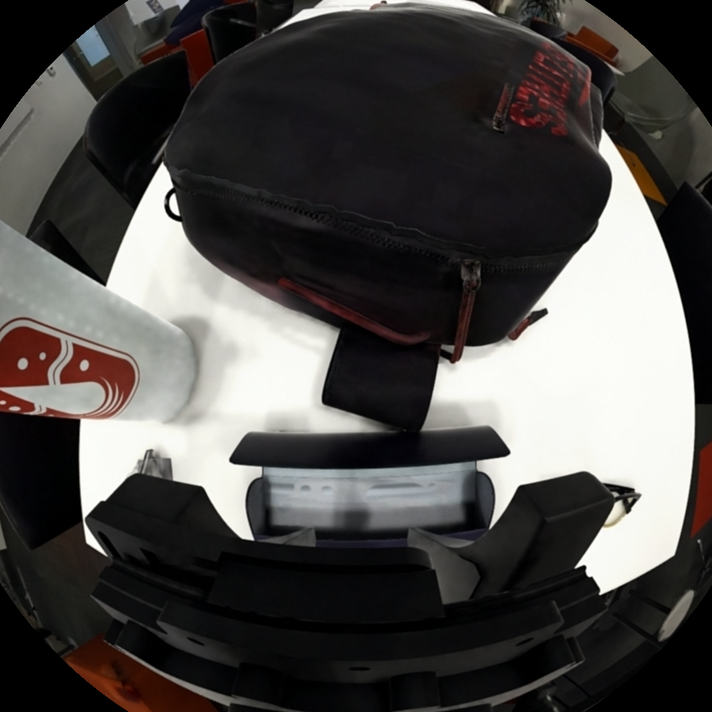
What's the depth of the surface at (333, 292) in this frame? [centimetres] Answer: 15.1 cm
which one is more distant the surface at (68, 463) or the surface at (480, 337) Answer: the surface at (68, 463)
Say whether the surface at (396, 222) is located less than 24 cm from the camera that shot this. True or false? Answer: true
